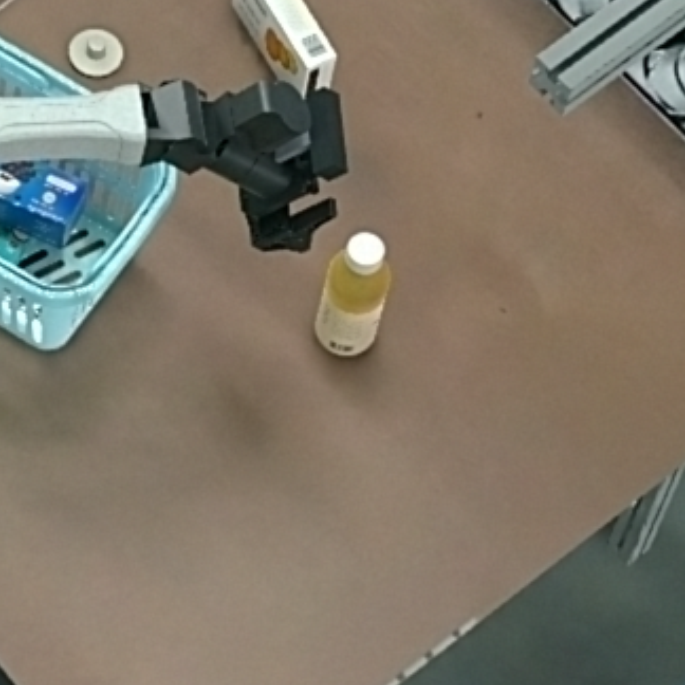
depth from camera for the light blue plastic basket at column 28, row 326
Reply in plain English. About 4.53 m.
the depth at the white narrow box at column 280, row 41? Reply in plain English. It's about 4.72 m away.
How far is the point at column 290, row 542 away from the white narrow box at column 280, row 41? Reply in plain English. Roughly 0.58 m.
What depth does the camera see the point at column 290, row 542 at? Reply in plain English. 4.50 m.
Can you tell how far the point at column 155, row 502 is from the camera? Reply in plain English. Approximately 4.51 m.
3 m — is the point at column 440, row 377 closer than that to the camera? Reply YES or NO. NO
What distance separates the point at column 159, row 574 from the camera? Reply in plain English. It's 4.47 m away.
Using depth, how far is the light blue plastic basket at column 28, row 326 from the point at column 540, row 157? Reply in plain English. It's about 0.63 m.
